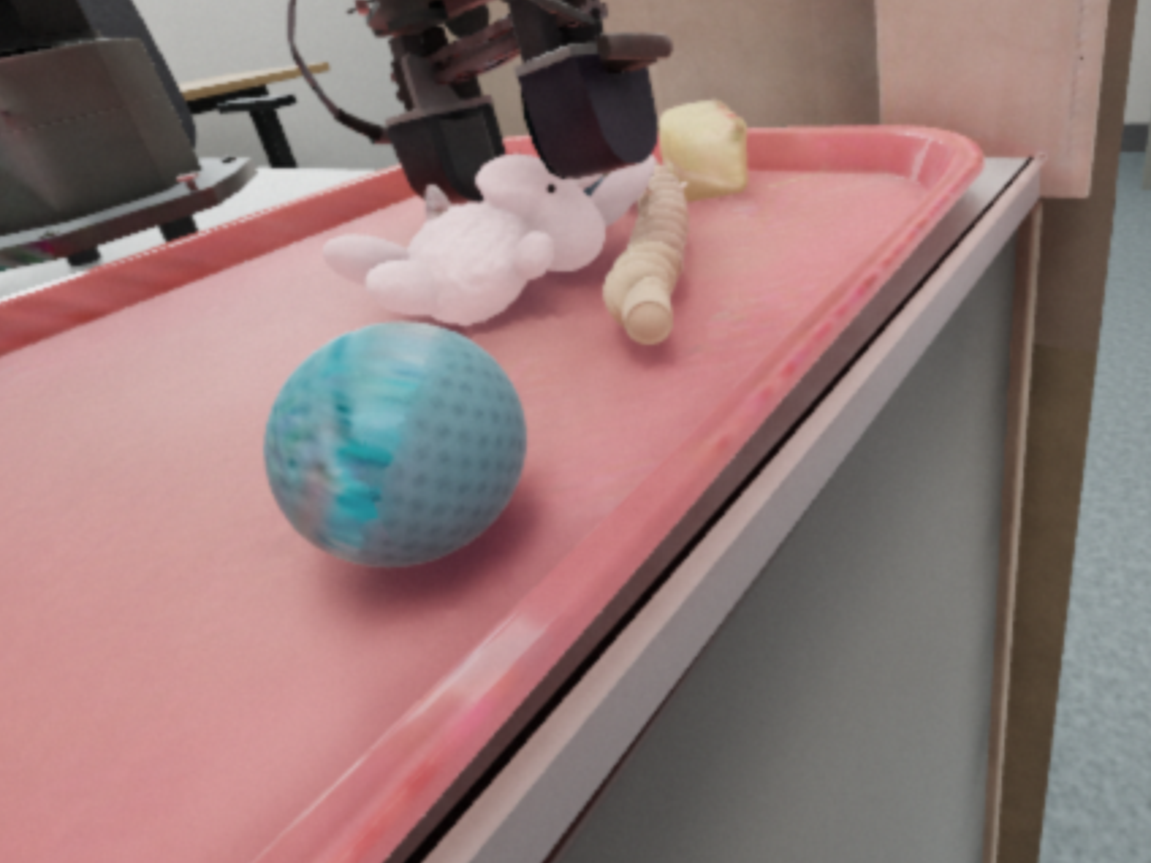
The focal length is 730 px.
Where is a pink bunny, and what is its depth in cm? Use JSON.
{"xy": [446, 280], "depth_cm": 20.7}
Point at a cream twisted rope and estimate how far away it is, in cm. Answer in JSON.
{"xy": [650, 289], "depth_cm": 18.0}
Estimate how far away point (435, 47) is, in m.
0.24
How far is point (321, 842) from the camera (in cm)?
7.1
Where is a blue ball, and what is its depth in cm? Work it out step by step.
Location: (356, 476)
Edge pixels: (394, 322), (394, 566)
Size in the image = 566 - 322 = 244 px
True size ≈ 3.9 cm
Depth = focal length × true size / size in the image = 730 × 3.9 / 244 = 11.7 cm
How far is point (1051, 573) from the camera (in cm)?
42.2
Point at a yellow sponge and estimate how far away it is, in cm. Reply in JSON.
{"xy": [718, 131], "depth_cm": 28.9}
